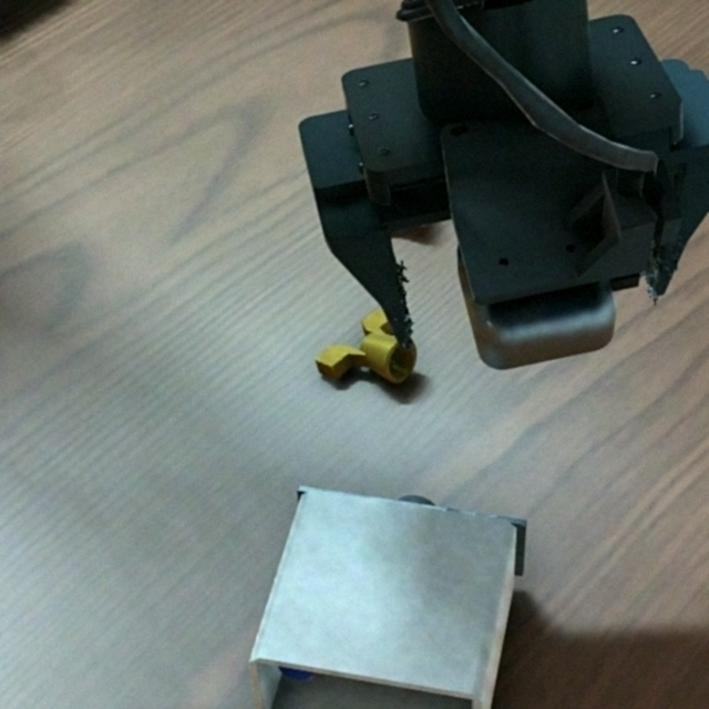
Find out if the surface at (x=39, y=390) is farther than 200 centimetres from the camera
Answer: No
What's the distance from my viewpoint to the surface at (x=68, y=668)? Answer in a sentence.
Answer: The estimated depth of the surface at (x=68, y=668) from the camera is 61.8 centimetres.
Estimate the distance from the camera to the surface at (x=382, y=613). Answer in a sentence.
Answer: The camera is separated from the surface at (x=382, y=613) by 57.4 centimetres.
Judging from the image, how far is the surface at (x=39, y=390) from the surface at (x=68, y=668)? Answer in a sentence.
Answer: Going straight from the surface at (x=39, y=390) to the surface at (x=68, y=668) covers 14.7 centimetres.
